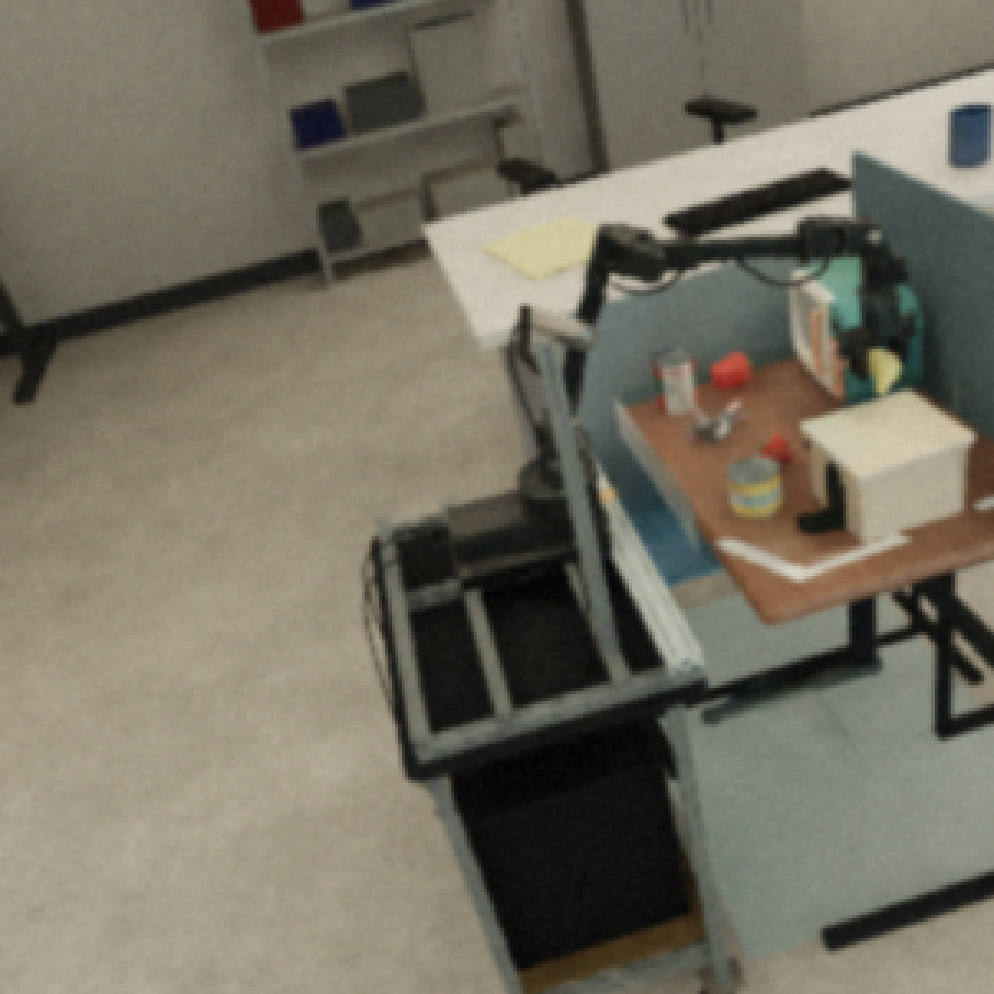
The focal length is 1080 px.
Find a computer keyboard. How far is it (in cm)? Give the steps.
Location: (742, 205)
Opposite edges: (672, 228), (845, 175)
Size in the image = √((845 - 672)² + (228 - 175)²) = 181 px
True size ≈ 35.7 cm
Distance = focal length · true size / size in the image = 1080 · 35.7 / 181 = 213.0 cm
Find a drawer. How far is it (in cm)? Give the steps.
Location: (890, 436)
Opposite edges: (809, 464), (963, 470)
Size in the image = √((963 - 809)² + (470 - 464)²) = 154 px
True size ≈ 18.0 cm
Distance = focal length · true size / size in the image = 1080 · 18.0 / 154 = 126.2 cm
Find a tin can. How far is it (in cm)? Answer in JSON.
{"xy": [755, 488], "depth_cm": 133.2}
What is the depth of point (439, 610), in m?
1.39
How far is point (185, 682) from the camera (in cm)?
247.1
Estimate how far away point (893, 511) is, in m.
1.26
